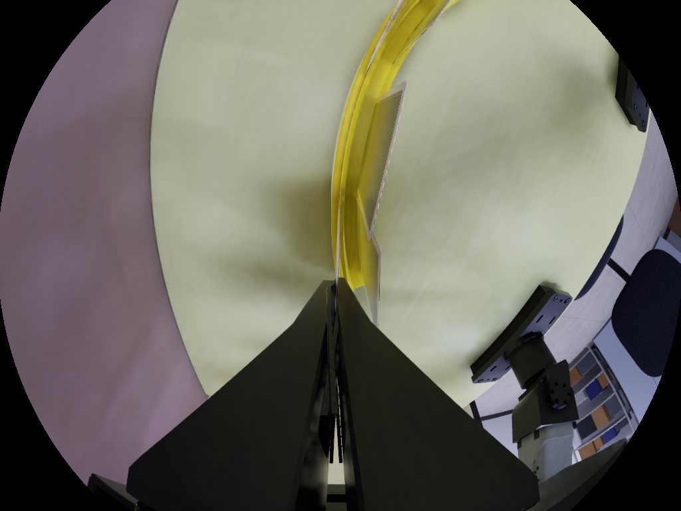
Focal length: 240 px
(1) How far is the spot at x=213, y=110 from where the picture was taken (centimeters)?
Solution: 13.8
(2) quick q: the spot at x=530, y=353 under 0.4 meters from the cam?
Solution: yep
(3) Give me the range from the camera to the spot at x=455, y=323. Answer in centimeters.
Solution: 26.1
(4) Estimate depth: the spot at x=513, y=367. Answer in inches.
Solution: 9.5
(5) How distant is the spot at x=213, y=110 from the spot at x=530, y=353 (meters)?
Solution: 0.430
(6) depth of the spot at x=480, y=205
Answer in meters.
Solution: 0.181
